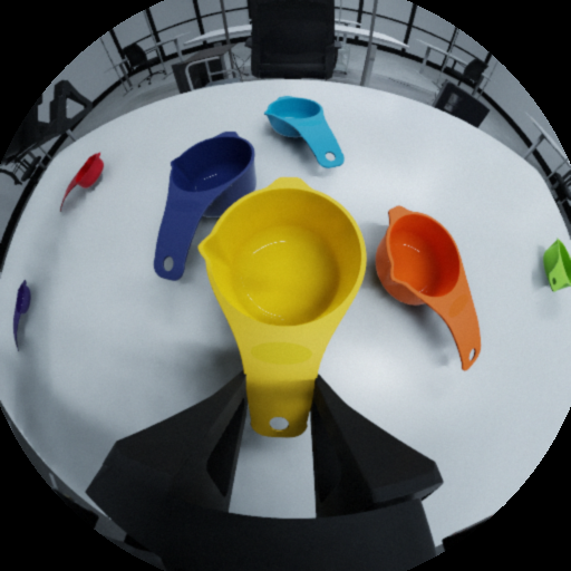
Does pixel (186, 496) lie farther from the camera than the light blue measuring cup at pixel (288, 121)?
No.
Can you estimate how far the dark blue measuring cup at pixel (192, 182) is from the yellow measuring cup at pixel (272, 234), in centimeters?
Straight line: 11 centimeters.
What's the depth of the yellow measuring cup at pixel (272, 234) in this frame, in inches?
The depth is 6 inches.
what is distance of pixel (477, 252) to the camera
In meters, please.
Pixel (477, 252) sits about 0.17 meters away.
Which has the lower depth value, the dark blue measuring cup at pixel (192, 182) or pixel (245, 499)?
I'd say pixel (245, 499).
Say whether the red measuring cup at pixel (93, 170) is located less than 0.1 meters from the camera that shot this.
No.
